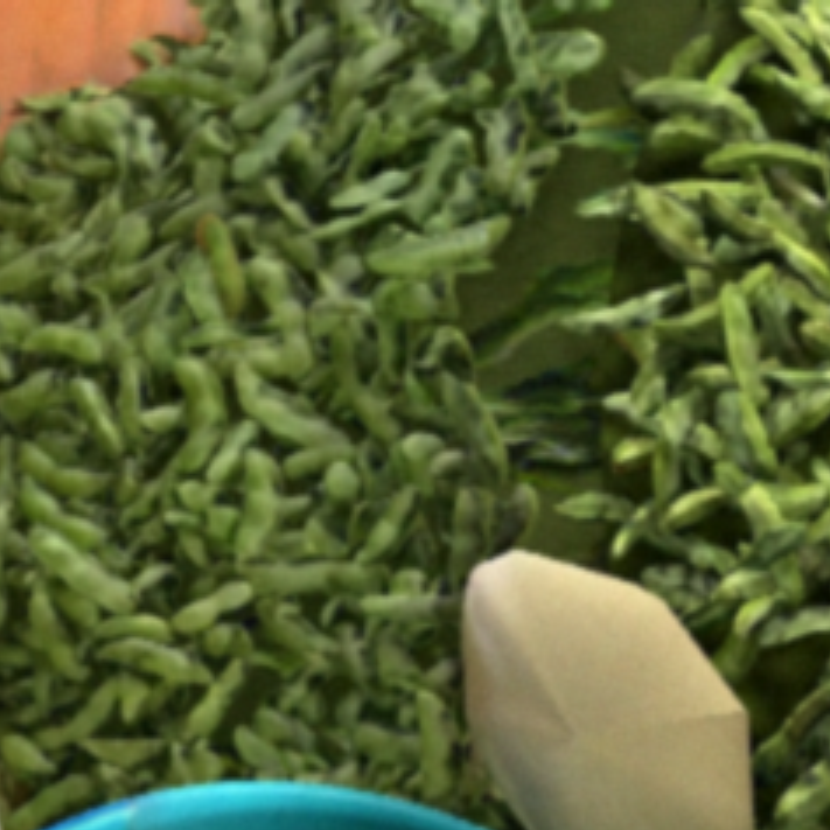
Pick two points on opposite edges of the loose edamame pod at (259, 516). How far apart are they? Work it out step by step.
True span ≈ 4.3 cm
Edge pixels: (254, 559), (268, 455)
Span in the image = √((268 - 254)² + (559 - 455)²) = 105 px
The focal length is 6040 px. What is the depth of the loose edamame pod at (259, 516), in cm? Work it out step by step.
Depth = focal length · true span / span in the image = 6040 · 4.3 / 105 = 247.4 cm
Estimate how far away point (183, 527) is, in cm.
247.6
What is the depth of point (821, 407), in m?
2.488
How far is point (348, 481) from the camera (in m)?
2.480
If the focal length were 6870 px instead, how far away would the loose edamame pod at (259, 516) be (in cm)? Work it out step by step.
Depth = focal length · true span / span in the image = 6870 · 4.3 / 105 = 281.3 cm
